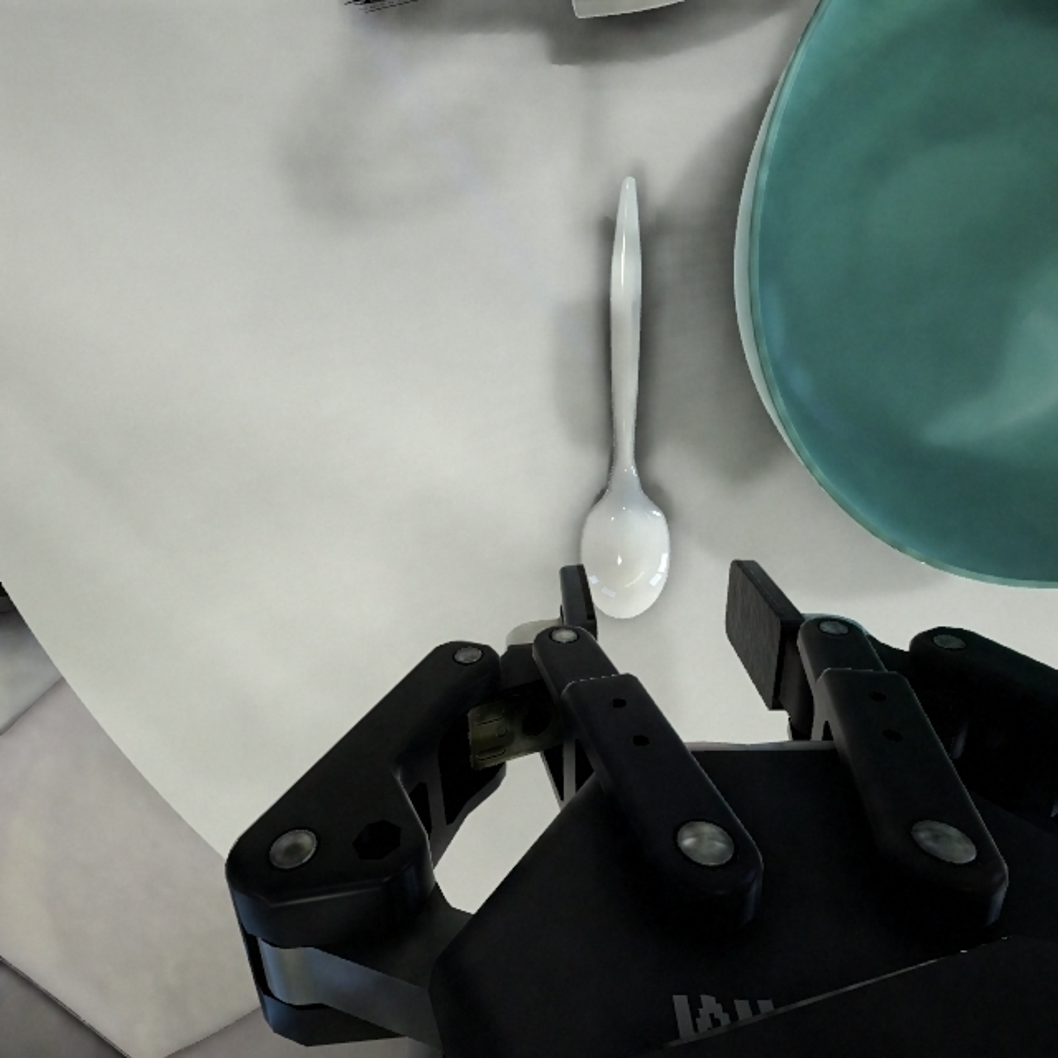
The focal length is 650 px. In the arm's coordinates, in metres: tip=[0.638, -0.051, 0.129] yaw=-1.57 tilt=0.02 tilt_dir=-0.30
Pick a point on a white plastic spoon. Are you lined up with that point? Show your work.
White plastic spoon: pixel (629, 577)
Where the gripper would land: (628, 538)
Offset right in the image ≈ 0.001 m
Offset up in the image ≈ -0.014 m
Image right, in the arm's axes = (cos(yaw), sin(yaw)) = (cos(-1.57), sin(-1.57)) = (0.001, -1.000)
Image up, in the arm's axes = (-sin(yaw), cos(yaw)) = (1.000, 0.001)
Move = offset right × image right + offset up × image up = 0.001 × (0.001, -1.000) + (-0.014) × (1.000, 0.001) = (-0.014, -0.001) m
Goal = tip + move = (0.638, -0.051) + (-0.014, -0.001) = (0.624, -0.052) m
Distance to move = √((-0.014)² + (-0.001)²) = 0.014 m
Lined up (within 0.02 m)? 0.014 < 0.02, so yes
